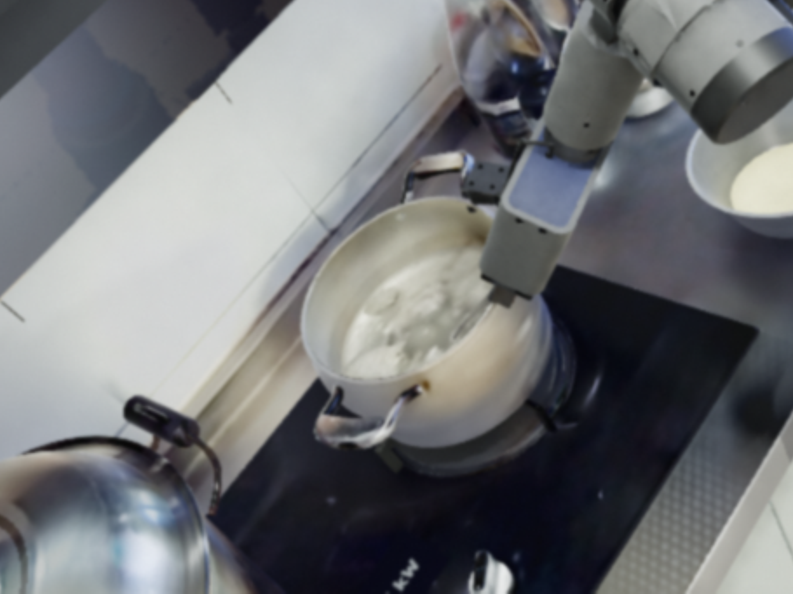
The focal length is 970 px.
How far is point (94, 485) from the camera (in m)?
0.66
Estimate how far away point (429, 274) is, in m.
0.96
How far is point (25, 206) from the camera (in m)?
0.51
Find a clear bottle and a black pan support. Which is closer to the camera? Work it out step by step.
Clear bottle: pixel (504, 37), depth ≈ 105.9 cm
Black pan support: pixel (542, 415), depth ≈ 85.9 cm
Depths: 85.9 < 105.9
Answer: black pan support
